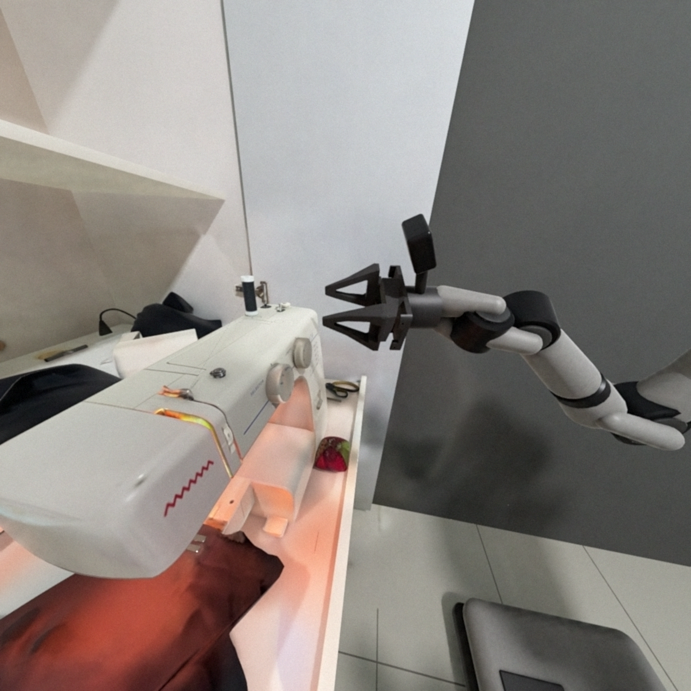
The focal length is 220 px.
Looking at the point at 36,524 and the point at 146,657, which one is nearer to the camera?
the point at 36,524

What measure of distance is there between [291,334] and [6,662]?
1.119ft

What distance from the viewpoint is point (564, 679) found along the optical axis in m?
0.56

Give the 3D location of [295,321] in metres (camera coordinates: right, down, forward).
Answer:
(-0.076, -0.036, 0.339)

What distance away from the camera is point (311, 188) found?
0.52 metres

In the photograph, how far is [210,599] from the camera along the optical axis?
0.696 ft

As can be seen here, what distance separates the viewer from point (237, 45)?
43.5 cm

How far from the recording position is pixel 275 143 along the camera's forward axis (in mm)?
491

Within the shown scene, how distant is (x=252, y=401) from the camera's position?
0.21 meters

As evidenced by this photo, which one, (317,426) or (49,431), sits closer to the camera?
(49,431)

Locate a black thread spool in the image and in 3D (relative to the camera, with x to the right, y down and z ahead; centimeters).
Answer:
[251, 298], at (-14.0, -7.0, 33.5)

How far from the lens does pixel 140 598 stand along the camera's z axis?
0.646 feet

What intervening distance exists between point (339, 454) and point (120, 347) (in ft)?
1.73

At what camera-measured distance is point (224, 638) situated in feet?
0.65

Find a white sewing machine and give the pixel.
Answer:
(190, 428)

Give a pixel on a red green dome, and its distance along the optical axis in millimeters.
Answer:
[325, 458], 405 millimeters

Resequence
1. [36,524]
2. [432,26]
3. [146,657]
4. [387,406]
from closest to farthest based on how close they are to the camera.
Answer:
[36,524]
[146,657]
[432,26]
[387,406]

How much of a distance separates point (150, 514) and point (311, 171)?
0.61m

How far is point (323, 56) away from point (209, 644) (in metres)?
0.83

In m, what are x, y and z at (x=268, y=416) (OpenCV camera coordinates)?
(-0.081, 0.074, 0.235)
